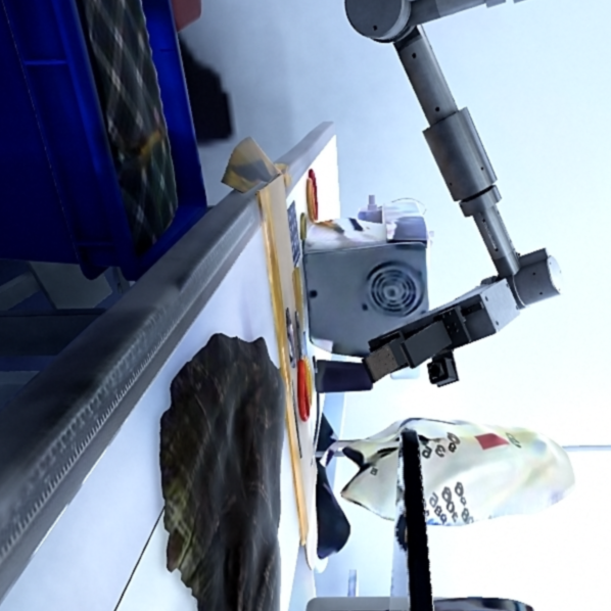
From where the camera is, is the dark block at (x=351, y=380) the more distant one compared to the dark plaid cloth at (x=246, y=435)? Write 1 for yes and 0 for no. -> 1
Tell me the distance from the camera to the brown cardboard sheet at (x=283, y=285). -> 86.7 centimeters.
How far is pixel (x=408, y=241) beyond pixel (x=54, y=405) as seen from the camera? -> 74.4 centimeters.
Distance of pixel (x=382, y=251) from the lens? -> 101.6 centimeters.
